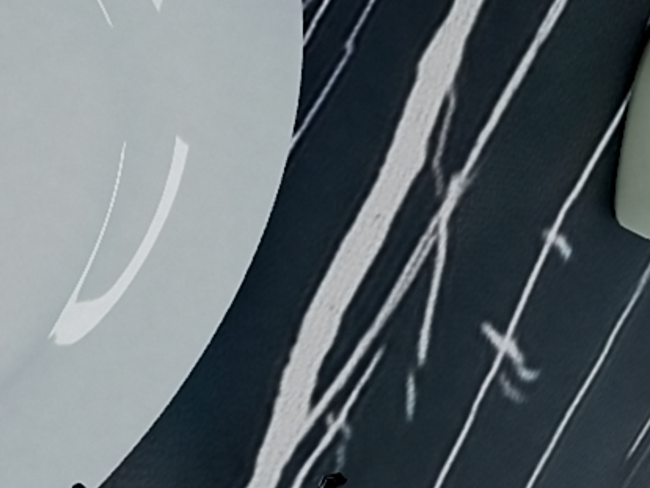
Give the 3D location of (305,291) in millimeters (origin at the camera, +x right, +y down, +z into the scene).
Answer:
(-4, 10, 305)

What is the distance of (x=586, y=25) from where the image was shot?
0.340 metres

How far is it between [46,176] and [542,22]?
14.4 cm

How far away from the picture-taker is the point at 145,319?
0.247 meters

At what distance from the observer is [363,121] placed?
28.8cm

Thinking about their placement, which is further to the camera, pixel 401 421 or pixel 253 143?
pixel 401 421

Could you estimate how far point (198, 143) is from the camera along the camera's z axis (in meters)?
0.235

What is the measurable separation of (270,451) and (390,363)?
41 mm

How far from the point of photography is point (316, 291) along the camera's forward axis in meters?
0.308

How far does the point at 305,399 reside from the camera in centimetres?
32.9

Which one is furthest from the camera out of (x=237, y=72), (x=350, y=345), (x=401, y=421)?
(x=401, y=421)

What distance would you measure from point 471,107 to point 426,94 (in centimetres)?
2.1

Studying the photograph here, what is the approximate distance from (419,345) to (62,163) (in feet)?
0.516

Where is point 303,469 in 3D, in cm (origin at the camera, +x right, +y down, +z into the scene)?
(-0.5, 5.5, 34.7)

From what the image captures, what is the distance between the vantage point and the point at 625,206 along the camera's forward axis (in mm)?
400

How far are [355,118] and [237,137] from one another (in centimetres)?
5.2

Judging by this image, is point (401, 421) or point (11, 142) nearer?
point (11, 142)

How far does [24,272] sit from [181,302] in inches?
1.27

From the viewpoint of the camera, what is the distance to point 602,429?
1.647 ft

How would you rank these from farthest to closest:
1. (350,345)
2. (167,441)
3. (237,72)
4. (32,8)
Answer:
1. (350,345)
2. (167,441)
3. (237,72)
4. (32,8)

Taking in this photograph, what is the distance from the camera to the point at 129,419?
0.254 meters

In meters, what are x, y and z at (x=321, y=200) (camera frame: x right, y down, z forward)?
(-0.001, -0.009, 0.291)

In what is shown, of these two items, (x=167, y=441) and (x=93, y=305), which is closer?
(x=93, y=305)
